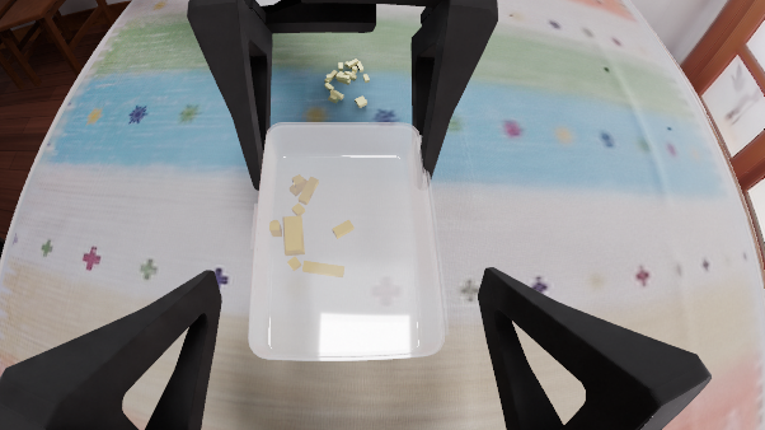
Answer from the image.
Along the tool axis, the translucent box at pixel (333, 180) sits beyond the tool tip by 35mm.
Centering the tool tip on the translucent box at pixel (333, 180) calls for a sideways translation of 5mm left.
Measured against the claw, pixel (66, 163) lies left.
